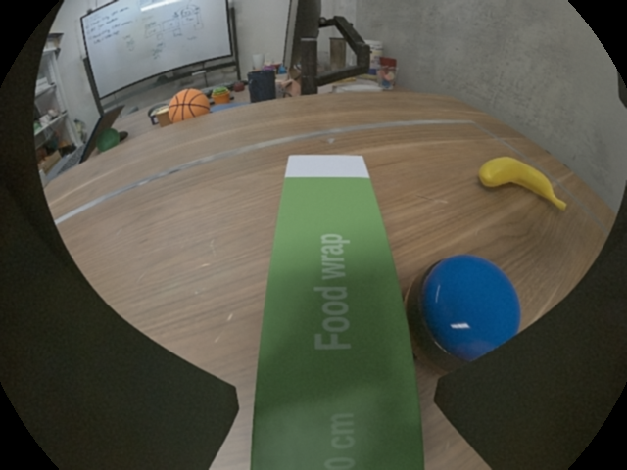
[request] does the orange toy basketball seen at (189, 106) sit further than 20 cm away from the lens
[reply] yep
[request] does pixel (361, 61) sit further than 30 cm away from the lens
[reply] yep
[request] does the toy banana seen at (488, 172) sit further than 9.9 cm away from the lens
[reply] yep
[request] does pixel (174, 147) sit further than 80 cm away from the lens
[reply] nope
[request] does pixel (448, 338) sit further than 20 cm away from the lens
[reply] nope
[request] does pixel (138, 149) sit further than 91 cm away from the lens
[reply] nope
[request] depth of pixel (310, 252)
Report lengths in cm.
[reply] About 11.2 cm.
